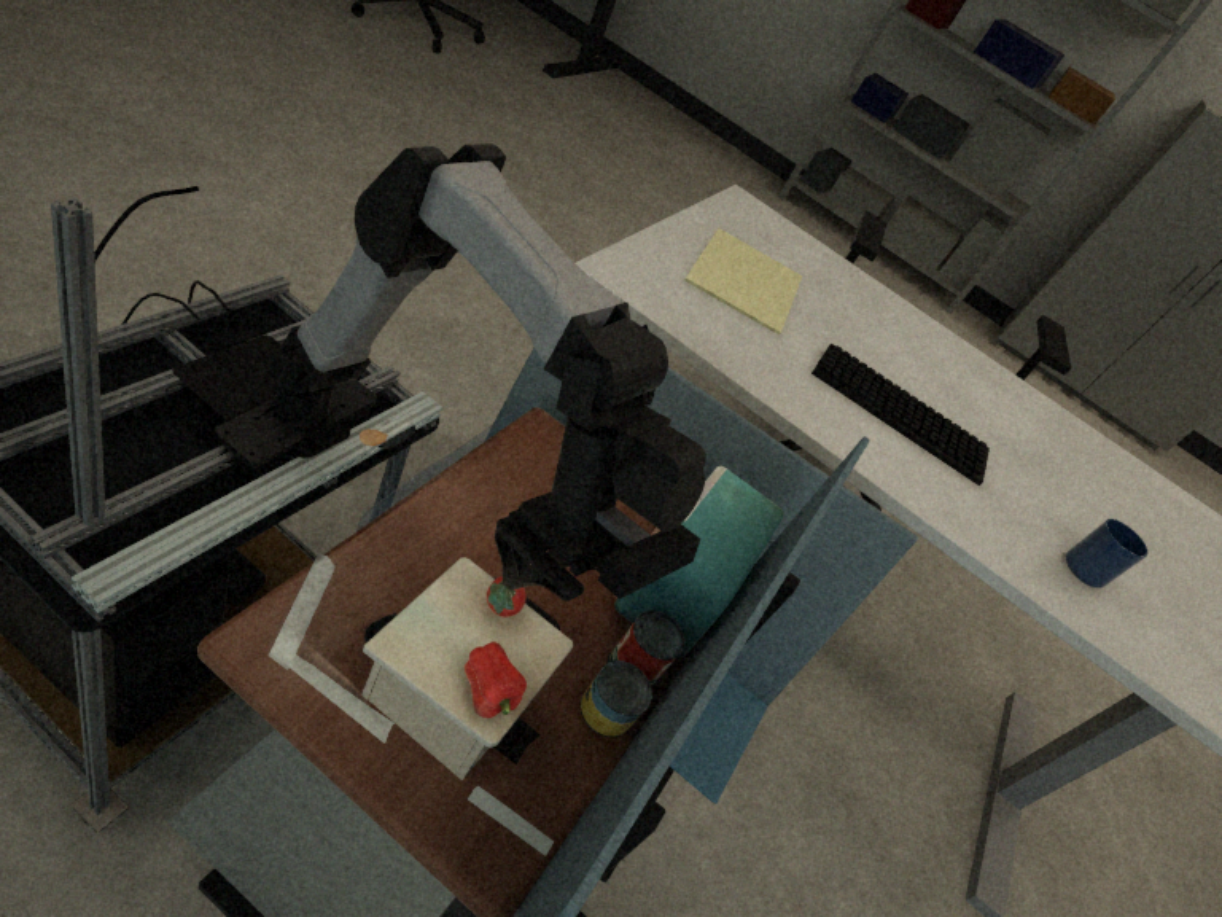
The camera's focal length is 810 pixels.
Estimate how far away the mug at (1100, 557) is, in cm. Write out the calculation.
Physical size ≈ 12.3 cm
Endpoints: (1075, 576), (1135, 531)
Apparent size = √((1135 − 1075)² + (576 − 531)²) = 75 px
Depth = focal length × physical size / apparent size = 810 × 12.3 / 75 = 132.8 cm
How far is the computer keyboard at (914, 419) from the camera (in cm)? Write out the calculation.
Physical size ≈ 35.7 cm
Endpoints: (821, 356), (986, 467)
Apparent size = √((986 − 821)² + (467 − 356)²) = 199 px
Depth = focal length × physical size / apparent size = 810 × 35.7 / 199 = 145.3 cm
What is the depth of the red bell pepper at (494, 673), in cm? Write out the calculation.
Physical size ≈ 6.6 cm
Endpoints: (487, 643), (504, 714)
Apparent size = √((504 − 487)² + (714 − 643)²) = 73 px
Depth = focal length × physical size / apparent size = 810 × 6.6 / 73 = 73.2 cm
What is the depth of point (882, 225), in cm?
227.6
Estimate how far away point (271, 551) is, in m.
1.444
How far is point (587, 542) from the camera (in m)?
0.691
